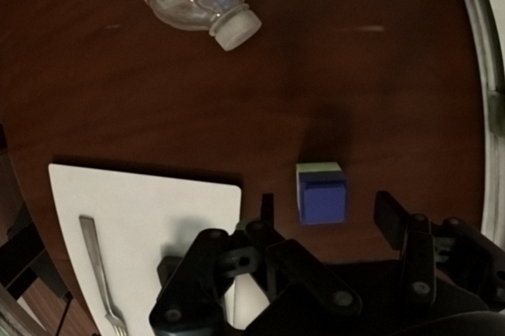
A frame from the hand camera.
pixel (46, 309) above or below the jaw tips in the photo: below
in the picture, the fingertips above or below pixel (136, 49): below
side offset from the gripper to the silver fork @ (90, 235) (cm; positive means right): -22
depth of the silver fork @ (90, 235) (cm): 23
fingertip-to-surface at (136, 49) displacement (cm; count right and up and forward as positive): [-14, 11, 5]
